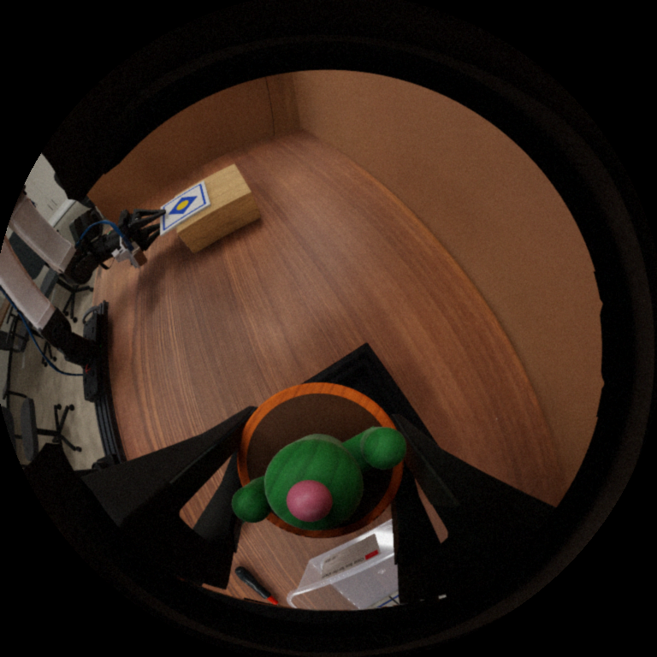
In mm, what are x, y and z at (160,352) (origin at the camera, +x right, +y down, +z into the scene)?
(-308, 45, 347)

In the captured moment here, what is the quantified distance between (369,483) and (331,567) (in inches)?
10.12

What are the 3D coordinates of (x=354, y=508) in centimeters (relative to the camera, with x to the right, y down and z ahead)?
(0.5, 3.6, 3.7)

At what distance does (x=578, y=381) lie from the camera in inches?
7.15

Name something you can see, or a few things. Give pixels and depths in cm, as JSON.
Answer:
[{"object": "cactus", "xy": [320, 491], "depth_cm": 3.1}, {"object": "block", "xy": [221, 193], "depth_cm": 37.6}, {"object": "tile", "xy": [184, 204], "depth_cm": 37.2}]

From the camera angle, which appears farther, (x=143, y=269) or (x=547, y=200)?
(x=143, y=269)

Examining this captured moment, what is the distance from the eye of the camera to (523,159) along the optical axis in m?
0.148

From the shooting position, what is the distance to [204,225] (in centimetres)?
37.3

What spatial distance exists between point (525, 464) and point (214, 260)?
2.231 feet

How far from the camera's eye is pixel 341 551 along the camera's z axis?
204 millimetres

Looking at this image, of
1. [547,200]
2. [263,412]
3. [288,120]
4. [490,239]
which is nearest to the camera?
[263,412]

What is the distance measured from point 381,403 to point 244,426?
19.3 cm

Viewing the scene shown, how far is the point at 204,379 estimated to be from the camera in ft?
1.070

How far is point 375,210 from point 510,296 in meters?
0.303

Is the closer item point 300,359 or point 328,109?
point 300,359

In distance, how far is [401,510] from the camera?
63mm

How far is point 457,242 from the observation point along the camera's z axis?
34.5 centimetres

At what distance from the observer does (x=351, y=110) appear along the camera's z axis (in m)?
0.362
